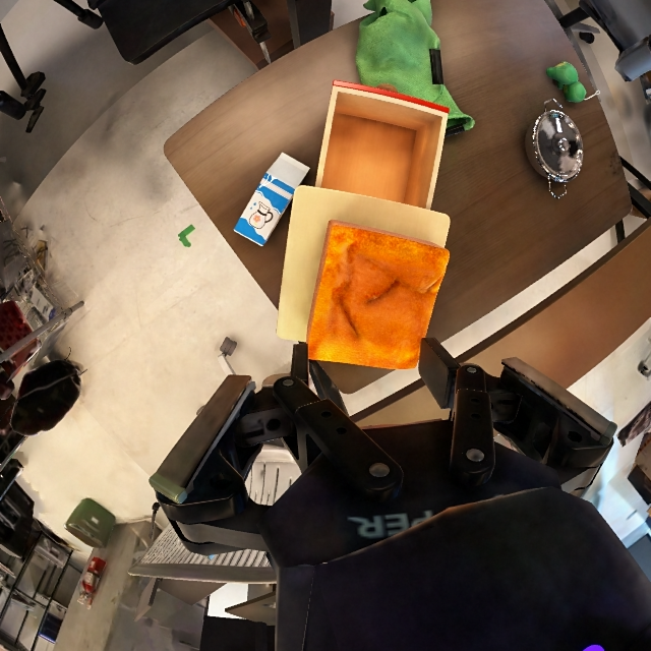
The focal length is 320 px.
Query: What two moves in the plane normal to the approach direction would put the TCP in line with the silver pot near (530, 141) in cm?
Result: 26.5 to the right / 19.3 up
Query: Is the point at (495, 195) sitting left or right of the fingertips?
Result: right
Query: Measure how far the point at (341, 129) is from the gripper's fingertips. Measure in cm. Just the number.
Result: 28.6
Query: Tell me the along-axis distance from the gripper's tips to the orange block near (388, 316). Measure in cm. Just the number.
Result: 7.6
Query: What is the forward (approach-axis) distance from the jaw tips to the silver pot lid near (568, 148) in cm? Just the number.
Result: 19.0
